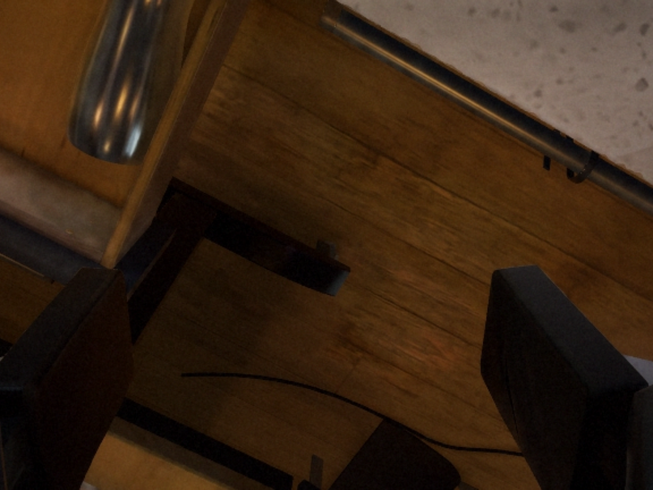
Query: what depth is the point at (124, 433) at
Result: The point at (124, 433) sits about 57.6 cm away.
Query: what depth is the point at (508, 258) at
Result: The point at (508, 258) sits about 127.2 cm away.
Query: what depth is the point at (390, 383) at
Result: The point at (390, 383) sits about 142.2 cm away.
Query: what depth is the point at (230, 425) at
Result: The point at (230, 425) sits about 151.0 cm away.
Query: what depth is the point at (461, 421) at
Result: The point at (461, 421) sits about 144.9 cm away.
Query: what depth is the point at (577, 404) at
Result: The point at (577, 404) sits about 7.5 cm away.
